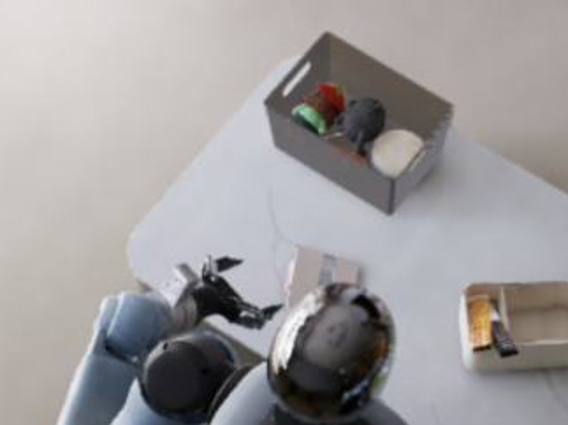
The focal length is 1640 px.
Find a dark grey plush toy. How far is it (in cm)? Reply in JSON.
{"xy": [366, 113], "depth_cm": 298.7}
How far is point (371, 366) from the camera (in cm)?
189.9
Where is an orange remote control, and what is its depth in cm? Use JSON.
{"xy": [484, 327], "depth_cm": 276.8}
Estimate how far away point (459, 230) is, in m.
2.974
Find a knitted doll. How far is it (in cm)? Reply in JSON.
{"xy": [333, 97], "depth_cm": 299.8}
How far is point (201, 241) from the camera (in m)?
2.914
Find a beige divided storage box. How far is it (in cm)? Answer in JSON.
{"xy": [544, 339], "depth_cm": 279.2}
